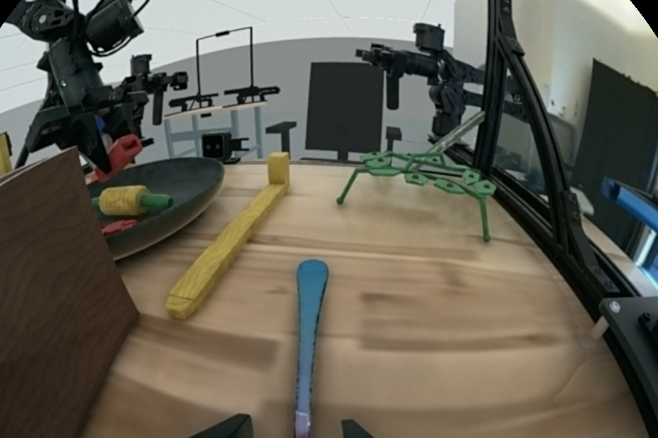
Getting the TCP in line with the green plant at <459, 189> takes 0.13m right and 0.12m up.
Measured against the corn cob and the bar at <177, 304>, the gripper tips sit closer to the bar.
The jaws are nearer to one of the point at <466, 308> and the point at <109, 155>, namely the point at <466, 308>.
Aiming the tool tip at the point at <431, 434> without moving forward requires 0.05m right and 0.02m down.
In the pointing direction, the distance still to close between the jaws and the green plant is 0.14m.
